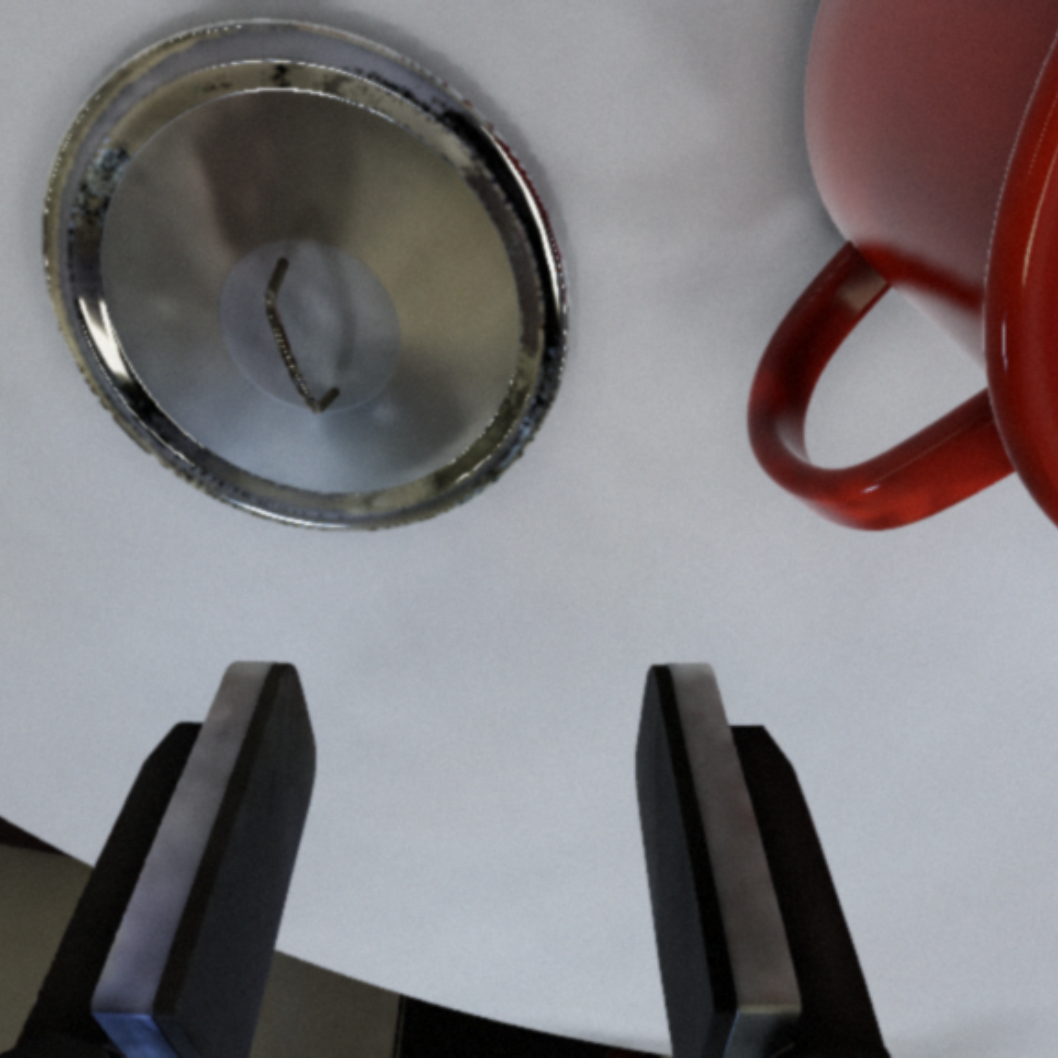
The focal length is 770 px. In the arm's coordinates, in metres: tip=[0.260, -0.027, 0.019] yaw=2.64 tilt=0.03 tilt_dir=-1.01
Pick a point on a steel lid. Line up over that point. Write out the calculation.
Steel lid: at (307, 335)
Where the gripper would land: (495, 389)
Offset right in the image ≈ -0.037 m
Offset up in the image ≈ 0.013 m
Image right, in the arm's axes = (cos(yaw), sin(yaw)) = (cos(2.64), sin(2.64)) = (-0.877, 0.481)
Image up, in the arm's axes = (-sin(yaw), cos(yaw)) = (-0.481, -0.877)
Move = offset right × image right + offset up × image up = -0.037 × (-0.877, 0.481) + 0.013 × (-0.481, -0.877) = (0.026, -0.029) m
Target = tip + move = (0.260, -0.027) + (0.026, -0.029) = (0.286, -0.056) m
Distance to move = √(0.026² + (-0.029)²) = 0.039 m
Already lined up (within 0.02 m)? 0.039 ≥ 0.02, so no
